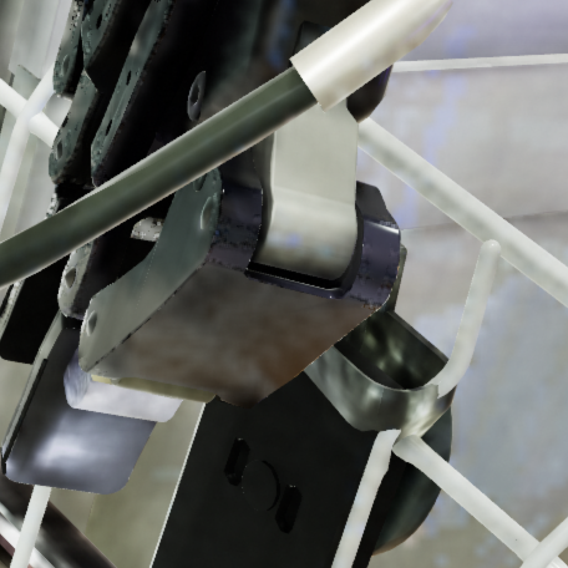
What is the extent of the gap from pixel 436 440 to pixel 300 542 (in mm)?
33

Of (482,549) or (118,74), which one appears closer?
(118,74)

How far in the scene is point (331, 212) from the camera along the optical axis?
34.0cm

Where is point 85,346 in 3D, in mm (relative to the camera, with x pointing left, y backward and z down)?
(31, -378, 10)

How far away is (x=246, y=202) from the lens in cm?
33.5

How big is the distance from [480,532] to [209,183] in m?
0.571

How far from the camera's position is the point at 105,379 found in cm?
39.4

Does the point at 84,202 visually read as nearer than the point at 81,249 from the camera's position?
Yes

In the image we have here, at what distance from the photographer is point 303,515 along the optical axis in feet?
1.547

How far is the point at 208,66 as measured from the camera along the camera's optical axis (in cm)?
36.3

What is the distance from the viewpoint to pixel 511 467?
886 millimetres

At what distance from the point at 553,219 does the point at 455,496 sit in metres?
0.384

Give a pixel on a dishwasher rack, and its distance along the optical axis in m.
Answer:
(310, 522), 0.470 m

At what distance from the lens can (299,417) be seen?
0.469 m

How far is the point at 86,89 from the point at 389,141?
0.244 feet

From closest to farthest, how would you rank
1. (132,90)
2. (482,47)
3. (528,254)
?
(132,90), (528,254), (482,47)

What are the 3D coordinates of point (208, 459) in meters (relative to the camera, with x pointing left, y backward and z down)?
(0.015, -0.491, 0.035)

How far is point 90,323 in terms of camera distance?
37.7 cm
